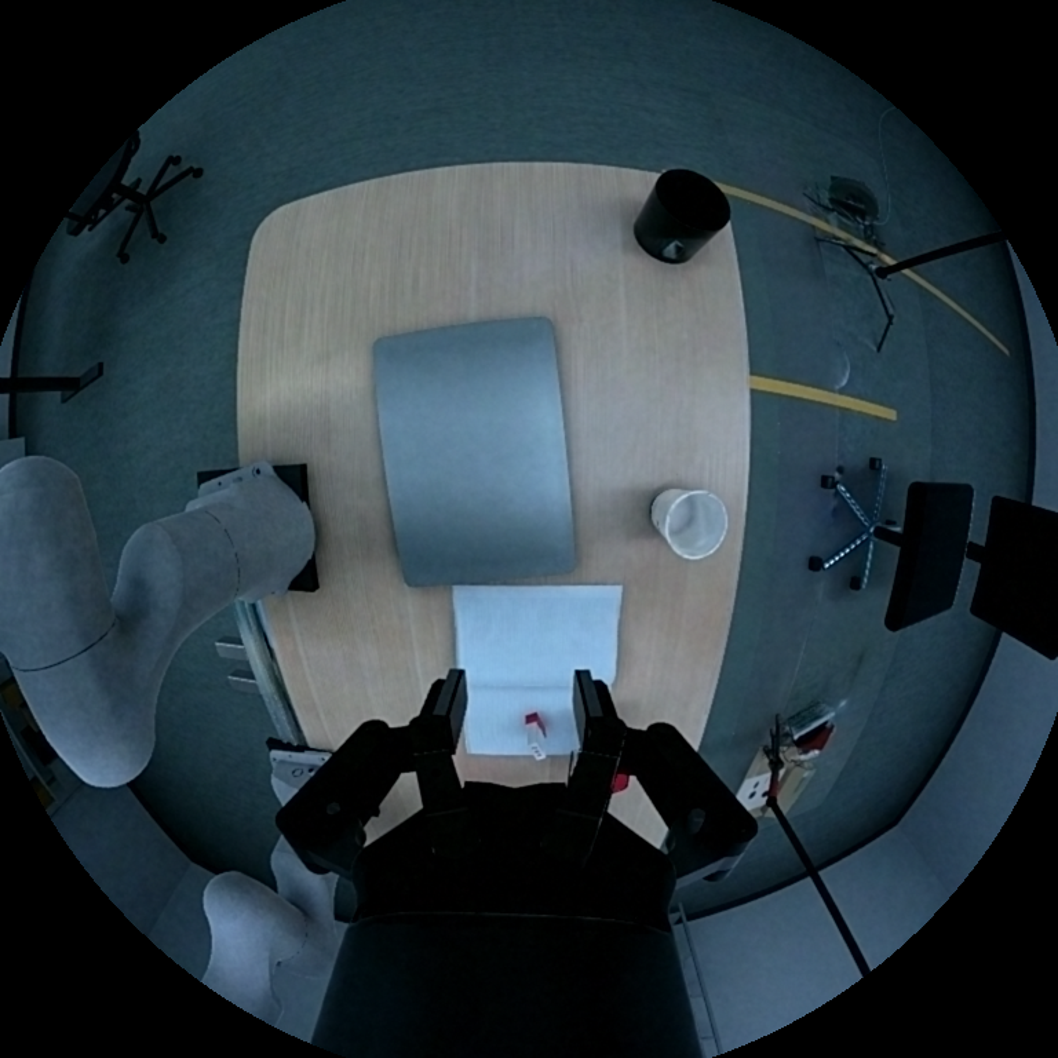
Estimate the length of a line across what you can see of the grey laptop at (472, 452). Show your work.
Actual span ≈ 21.1 cm
Edges: (384, 461), (565, 443)
Span in pixels = √((565 − 384)² + (461 − 443)²) = 182 px
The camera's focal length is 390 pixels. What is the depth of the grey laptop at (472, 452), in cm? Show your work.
Distance = focal length × actual span ÷ span in pixels = 390 × 21.1 ÷ 182 = 45.2 cm
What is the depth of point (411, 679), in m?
0.51
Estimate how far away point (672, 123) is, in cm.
81.4
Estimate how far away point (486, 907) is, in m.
0.06
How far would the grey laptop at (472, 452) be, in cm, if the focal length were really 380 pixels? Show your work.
Distance = focal length × actual span ÷ span in pixels = 380 × 21.1 ÷ 182 = 44.1 cm
